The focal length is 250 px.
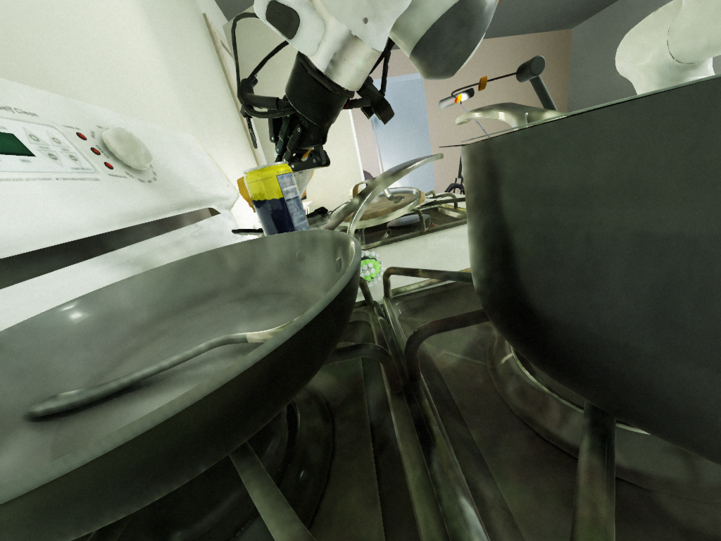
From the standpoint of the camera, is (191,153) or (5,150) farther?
(191,153)

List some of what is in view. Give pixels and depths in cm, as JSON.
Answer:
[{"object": "grate", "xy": [442, 496], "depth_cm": 9.2}, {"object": "spoon", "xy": [74, 396], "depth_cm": 12.6}, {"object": "oven knob", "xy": [139, 159], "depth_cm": 32.5}, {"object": "can", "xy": [275, 187], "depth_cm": 28.1}]

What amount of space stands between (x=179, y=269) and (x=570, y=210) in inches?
10.13

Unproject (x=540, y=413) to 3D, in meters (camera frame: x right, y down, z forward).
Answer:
(0.097, 0.077, 0.135)

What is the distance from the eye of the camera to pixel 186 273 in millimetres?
217

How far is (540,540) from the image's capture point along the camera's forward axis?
96 millimetres

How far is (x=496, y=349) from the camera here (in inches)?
7.21

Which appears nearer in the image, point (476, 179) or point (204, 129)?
point (476, 179)

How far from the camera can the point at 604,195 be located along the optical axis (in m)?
0.049

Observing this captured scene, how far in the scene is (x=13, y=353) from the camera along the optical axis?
0.138 meters

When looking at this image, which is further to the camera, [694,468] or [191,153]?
[191,153]

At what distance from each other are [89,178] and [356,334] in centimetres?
32.1

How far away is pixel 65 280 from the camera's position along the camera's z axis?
25.1cm

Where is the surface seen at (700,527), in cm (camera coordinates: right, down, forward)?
(12.2, 9.2, 9.0)

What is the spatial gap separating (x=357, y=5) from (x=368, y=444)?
358 mm

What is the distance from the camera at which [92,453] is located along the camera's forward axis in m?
0.048

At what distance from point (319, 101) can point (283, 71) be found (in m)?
1.701

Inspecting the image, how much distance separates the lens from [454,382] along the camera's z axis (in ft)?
0.552
